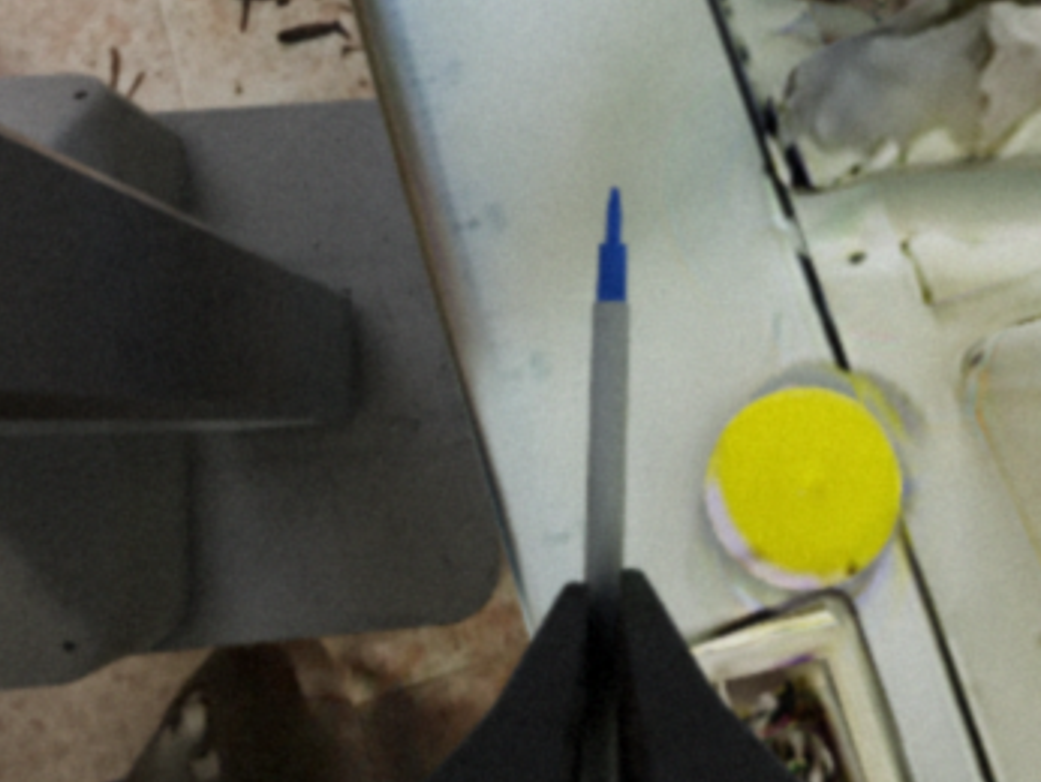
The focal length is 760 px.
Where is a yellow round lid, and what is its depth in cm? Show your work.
Pixel: (798, 527)
Edge pixels: (803, 387), (803, 589)
Size in pixels = 589 − 387 = 202 px
Real size ≈ 5.5 cm
Depth = focal length × real size / size in pixels = 760 × 5.5 / 202 = 20.7 cm
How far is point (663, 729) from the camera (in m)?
0.07
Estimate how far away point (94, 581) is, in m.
0.57
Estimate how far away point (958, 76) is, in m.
0.22
